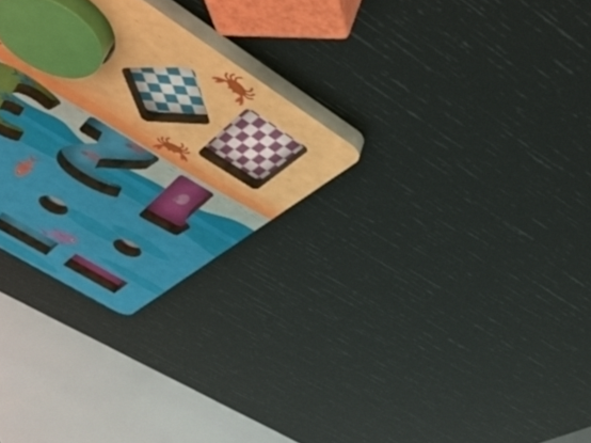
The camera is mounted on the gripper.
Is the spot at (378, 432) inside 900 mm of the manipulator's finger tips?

yep

